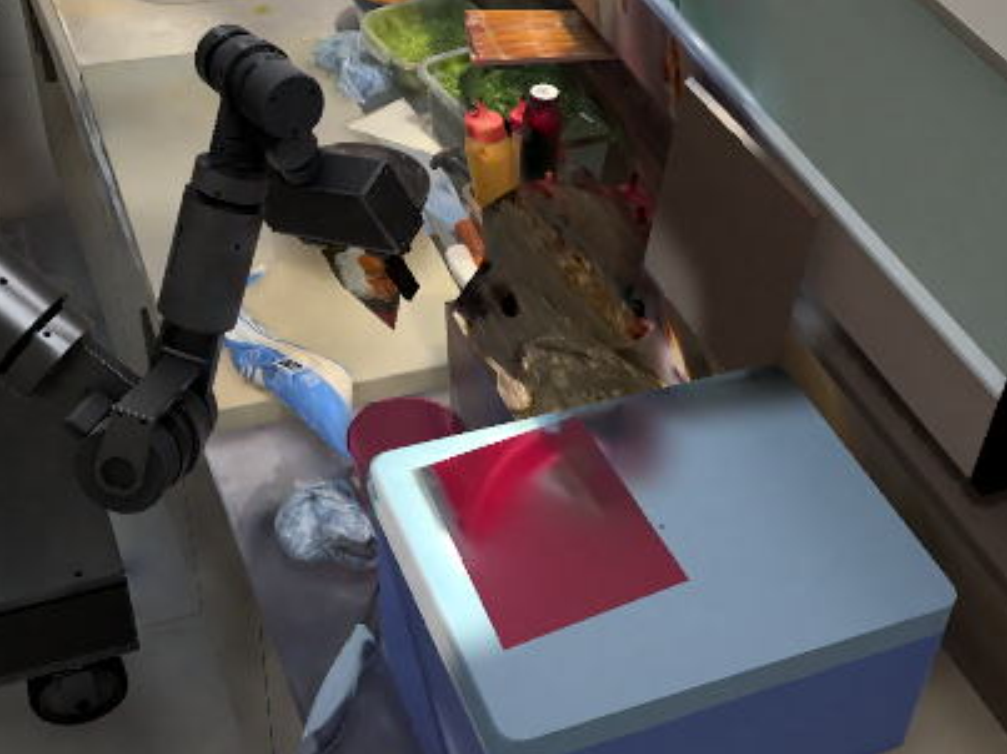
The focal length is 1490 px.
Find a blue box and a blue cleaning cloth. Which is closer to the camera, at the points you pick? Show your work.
Blue box: pixel (540, 587), depth ≈ 120.7 cm
Blue cleaning cloth: pixel (356, 71), depth ≈ 204.2 cm
Compare the depths: 120.7 < 204.2
Closer to the camera: blue box
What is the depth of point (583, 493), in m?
1.290
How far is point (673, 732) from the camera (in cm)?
118.4
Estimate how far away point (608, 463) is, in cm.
132.0
